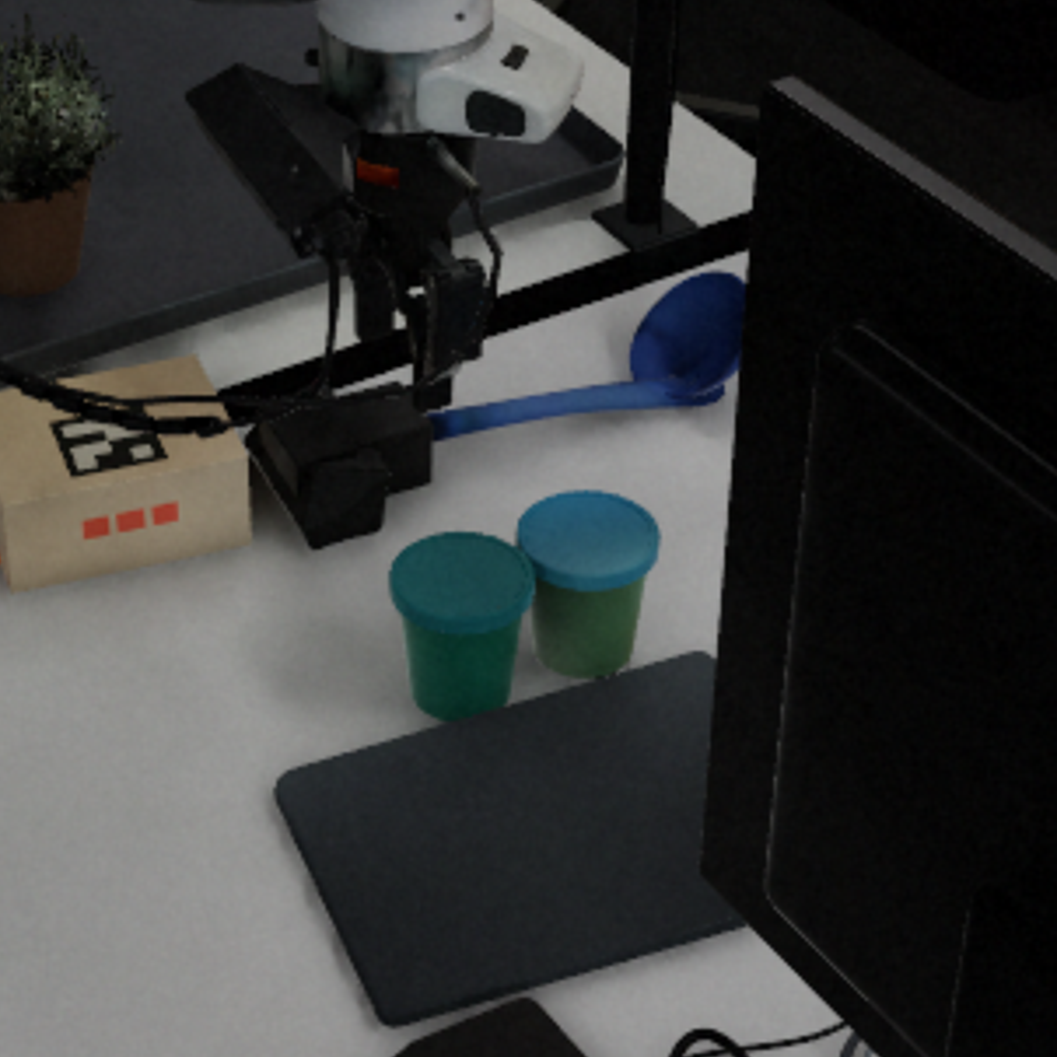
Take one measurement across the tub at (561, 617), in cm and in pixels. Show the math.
True span ~ 5.3 cm
Edges: (532, 629), (636, 626)
Span in pixels = sqrt((636 - 532)**2 + (629 - 626)**2) = 104 px
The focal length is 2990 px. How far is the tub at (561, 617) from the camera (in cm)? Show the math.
Distance from the camera = focal length * true span / span in pixels = 2990 * 5.3 / 104 = 152.4 cm
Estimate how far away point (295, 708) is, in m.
1.530
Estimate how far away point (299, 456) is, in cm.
162.2
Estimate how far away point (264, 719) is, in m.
1.524
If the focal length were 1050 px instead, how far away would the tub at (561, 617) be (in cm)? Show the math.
Distance from the camera = focal length * true span / span in pixels = 1050 * 5.3 / 104 = 53.5 cm
